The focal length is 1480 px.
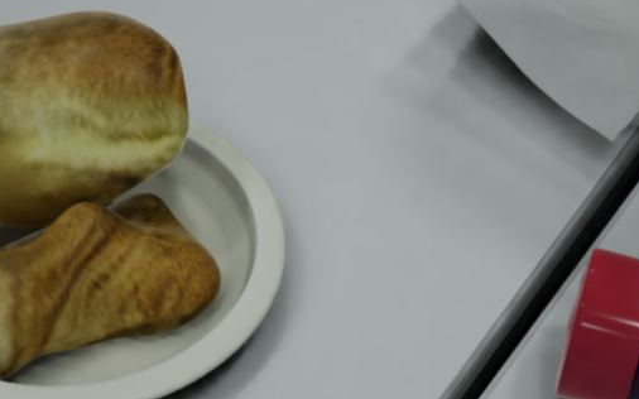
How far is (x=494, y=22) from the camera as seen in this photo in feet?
1.902

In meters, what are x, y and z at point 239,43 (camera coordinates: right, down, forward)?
(-0.033, -0.064, 0.608)

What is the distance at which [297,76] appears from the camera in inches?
23.42

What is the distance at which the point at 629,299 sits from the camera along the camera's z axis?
0.447 m

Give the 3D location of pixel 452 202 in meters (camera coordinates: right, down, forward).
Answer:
(0.049, 0.001, 0.546)

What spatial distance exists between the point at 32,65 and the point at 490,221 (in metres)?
0.177

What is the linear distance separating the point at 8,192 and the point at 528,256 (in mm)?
185

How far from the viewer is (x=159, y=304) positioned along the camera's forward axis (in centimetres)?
47.9

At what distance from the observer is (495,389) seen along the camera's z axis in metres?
0.482

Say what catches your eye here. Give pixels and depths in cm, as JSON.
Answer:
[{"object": "light golden bread", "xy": [81, 123], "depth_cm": 46.1}]

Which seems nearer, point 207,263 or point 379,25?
point 207,263

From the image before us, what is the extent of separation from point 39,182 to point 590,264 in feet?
0.567

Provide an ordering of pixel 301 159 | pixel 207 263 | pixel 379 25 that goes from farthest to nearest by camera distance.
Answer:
pixel 379 25 → pixel 301 159 → pixel 207 263

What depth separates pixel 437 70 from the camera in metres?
0.603

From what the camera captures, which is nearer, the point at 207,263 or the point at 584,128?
the point at 207,263

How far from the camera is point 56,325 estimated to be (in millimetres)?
463

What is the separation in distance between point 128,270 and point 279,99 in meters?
0.134

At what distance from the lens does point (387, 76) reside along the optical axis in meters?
0.598
